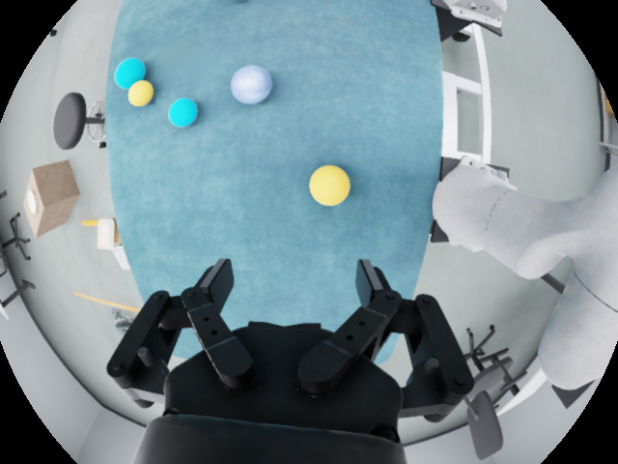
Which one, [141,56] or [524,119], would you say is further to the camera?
[524,119]

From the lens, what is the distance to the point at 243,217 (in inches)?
15.31

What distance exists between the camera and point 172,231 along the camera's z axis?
0.396m

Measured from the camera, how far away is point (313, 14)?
0.849 feet

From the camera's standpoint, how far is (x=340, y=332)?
7.6 cm

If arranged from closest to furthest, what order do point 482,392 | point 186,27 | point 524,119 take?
point 186,27
point 524,119
point 482,392

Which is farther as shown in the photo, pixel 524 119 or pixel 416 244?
pixel 524 119

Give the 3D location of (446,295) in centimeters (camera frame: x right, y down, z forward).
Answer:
(98.5, 45.3, 136.6)

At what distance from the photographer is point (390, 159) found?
35.6 cm

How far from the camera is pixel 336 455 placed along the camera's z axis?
2.5cm

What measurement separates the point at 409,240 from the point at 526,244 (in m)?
0.242

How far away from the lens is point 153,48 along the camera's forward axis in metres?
0.259

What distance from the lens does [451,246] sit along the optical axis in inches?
48.27

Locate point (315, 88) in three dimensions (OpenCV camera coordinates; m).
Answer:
(0.010, -0.231, 0.313)

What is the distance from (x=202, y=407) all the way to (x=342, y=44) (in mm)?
442

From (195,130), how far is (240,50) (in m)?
0.161

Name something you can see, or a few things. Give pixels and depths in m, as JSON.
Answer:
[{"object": "small yellow ball", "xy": [137, 97], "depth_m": 0.259}, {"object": "purple blue shiny ball", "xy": [250, 77], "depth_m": 0.253}, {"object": "small blue ball", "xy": [183, 115], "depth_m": 0.281}, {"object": "carton", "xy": [54, 208], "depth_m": 0.822}, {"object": "plastic container", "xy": [106, 232], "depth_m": 0.830}, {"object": "large blue ball", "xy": [129, 74], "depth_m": 0.235}]

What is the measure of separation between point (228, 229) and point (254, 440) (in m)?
0.399
